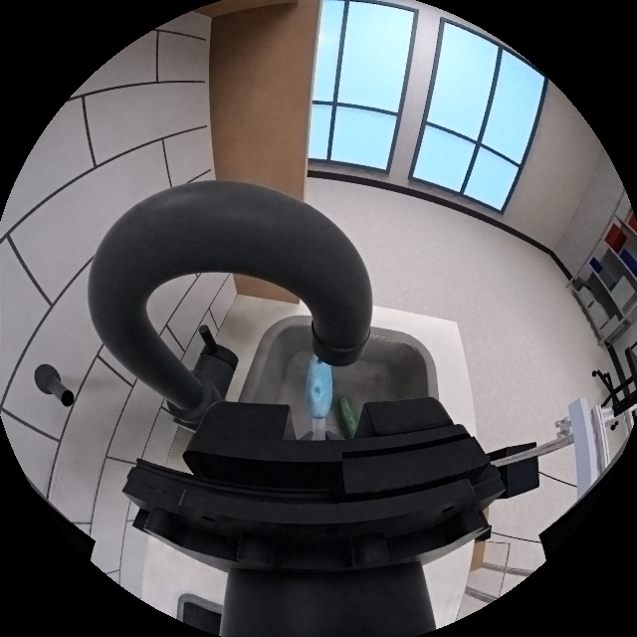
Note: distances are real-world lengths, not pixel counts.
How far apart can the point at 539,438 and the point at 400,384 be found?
1.351m

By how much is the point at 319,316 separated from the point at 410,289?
4.564 ft

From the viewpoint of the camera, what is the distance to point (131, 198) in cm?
8.0

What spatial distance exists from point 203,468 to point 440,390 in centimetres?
22.3

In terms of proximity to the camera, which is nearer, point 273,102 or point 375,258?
point 273,102

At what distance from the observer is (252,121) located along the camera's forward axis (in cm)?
11.5

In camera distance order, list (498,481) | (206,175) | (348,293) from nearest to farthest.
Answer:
(498,481) < (348,293) < (206,175)

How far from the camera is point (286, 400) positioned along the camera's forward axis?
0.249m

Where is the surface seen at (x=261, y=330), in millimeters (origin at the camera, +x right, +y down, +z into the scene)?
(-59, 13, 230)

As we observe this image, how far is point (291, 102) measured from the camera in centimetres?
10.3

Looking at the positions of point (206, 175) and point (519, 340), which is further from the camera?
point (519, 340)

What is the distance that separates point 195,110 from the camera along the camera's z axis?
93 millimetres

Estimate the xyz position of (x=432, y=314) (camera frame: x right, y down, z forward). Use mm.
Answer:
(658, -26, 1214)

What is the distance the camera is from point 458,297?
52.70 inches

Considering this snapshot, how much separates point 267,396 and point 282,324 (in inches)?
2.88

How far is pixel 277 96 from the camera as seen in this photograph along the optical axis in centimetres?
9.9

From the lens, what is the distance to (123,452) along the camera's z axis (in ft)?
0.293
